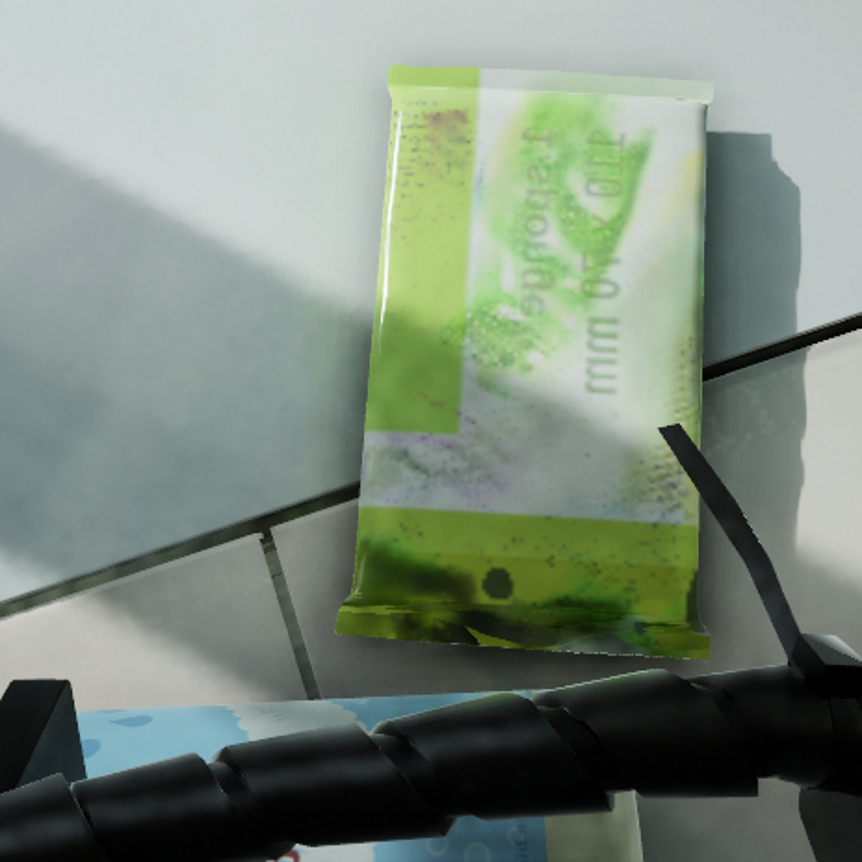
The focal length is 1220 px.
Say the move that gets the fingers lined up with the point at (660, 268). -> right: 4.2cm / up: 1.6cm
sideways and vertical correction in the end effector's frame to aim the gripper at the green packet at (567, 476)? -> right: 2.2cm / down: 2.0cm
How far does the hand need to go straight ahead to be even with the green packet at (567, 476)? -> ~9.6cm
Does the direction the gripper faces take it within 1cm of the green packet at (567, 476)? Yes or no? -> no
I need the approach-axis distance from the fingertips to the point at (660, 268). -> ~12.3cm
